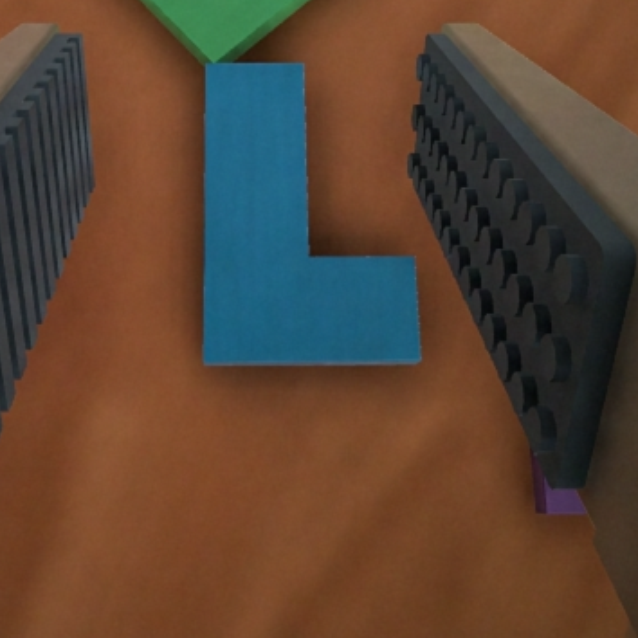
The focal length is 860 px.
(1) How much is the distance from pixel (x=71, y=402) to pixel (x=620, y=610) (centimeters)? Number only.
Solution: 7.9
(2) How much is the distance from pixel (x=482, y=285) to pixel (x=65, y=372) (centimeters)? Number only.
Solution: 6.7
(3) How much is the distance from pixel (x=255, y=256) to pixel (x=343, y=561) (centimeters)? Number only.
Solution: 4.3
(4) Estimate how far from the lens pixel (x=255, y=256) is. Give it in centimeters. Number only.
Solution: 12.0
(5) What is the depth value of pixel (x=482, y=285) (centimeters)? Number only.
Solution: 7.7
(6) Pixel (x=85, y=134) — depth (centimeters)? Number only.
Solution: 9.7
